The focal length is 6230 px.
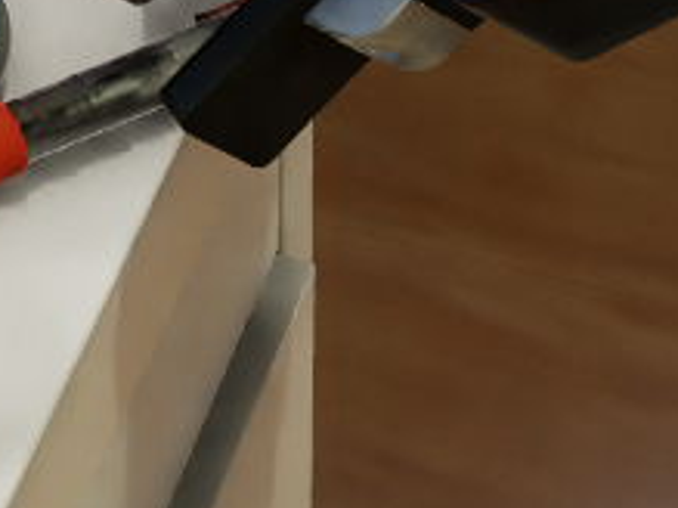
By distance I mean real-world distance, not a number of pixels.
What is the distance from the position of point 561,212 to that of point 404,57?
1007mm

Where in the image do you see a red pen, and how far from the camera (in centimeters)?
(66, 119), 89.7 centimeters

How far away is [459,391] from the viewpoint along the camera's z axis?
1.82 metres

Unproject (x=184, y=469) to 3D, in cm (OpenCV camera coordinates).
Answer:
(-2.6, 3.7, 106.3)

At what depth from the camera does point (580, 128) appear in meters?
1.89

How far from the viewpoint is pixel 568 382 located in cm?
182.6

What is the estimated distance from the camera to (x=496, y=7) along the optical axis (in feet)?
2.76

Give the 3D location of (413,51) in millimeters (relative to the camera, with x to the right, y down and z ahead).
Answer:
(10, -28, 863)

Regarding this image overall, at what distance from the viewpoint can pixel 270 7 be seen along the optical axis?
0.86m

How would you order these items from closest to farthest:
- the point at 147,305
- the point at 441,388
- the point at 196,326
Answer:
the point at 147,305
the point at 196,326
the point at 441,388

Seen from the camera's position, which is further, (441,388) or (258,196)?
(441,388)

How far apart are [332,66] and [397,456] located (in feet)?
3.07

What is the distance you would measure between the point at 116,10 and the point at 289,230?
181mm

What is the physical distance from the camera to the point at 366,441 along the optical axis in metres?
1.81

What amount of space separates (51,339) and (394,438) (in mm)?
933

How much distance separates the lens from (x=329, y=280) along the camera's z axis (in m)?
1.85

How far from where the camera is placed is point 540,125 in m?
1.89
